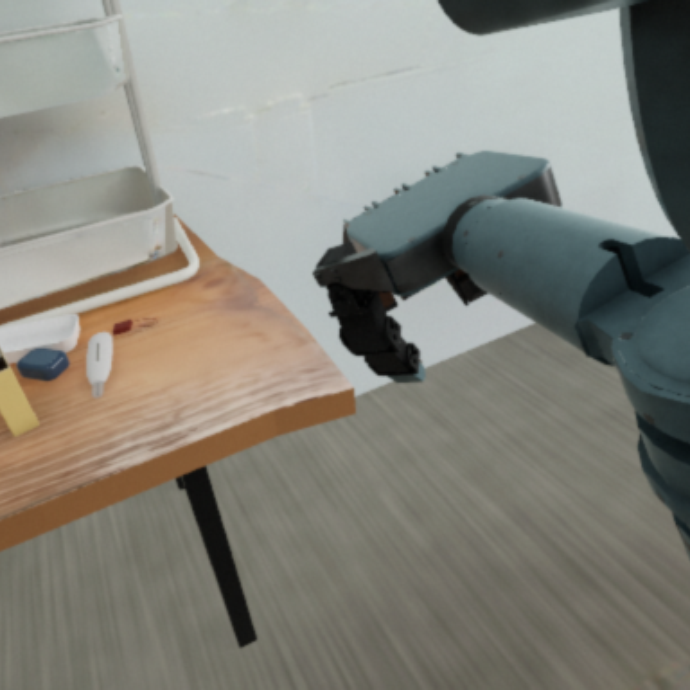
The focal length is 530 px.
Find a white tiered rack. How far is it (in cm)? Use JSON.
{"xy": [110, 239], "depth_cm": 85.3}
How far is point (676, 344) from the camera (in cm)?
15.2
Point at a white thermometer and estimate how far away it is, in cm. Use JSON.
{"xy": [101, 365], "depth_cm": 71.1}
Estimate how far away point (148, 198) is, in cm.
112.1
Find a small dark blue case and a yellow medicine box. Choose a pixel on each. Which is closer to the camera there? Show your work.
Small dark blue case: at (47, 362), depth ≈ 71.9 cm
Yellow medicine box: at (8, 389), depth ≈ 60.7 cm
Depths: 60.7 < 71.9
Answer: yellow medicine box
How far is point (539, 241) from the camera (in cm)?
21.2
